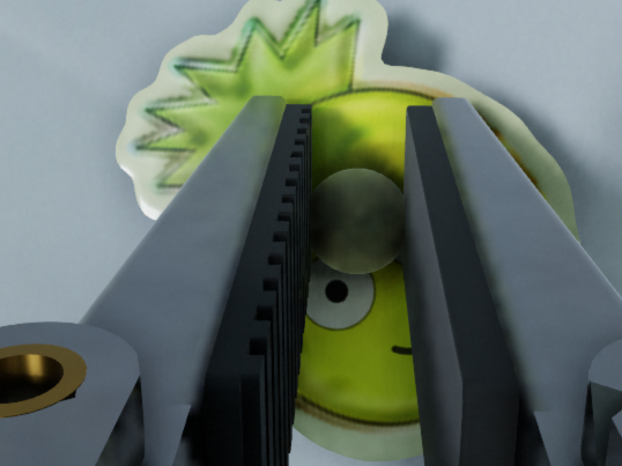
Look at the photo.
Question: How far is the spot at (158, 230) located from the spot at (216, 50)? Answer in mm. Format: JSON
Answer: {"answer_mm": 54}

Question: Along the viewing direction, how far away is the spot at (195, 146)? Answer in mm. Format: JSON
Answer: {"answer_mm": 117}

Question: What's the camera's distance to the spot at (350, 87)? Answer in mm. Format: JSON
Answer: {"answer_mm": 116}

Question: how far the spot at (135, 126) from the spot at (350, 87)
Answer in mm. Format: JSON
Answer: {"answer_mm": 28}

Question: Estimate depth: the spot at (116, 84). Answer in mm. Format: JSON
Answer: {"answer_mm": 153}

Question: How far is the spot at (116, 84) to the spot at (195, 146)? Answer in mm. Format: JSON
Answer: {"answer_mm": 43}

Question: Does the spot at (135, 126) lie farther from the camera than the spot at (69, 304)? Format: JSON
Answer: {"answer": false}

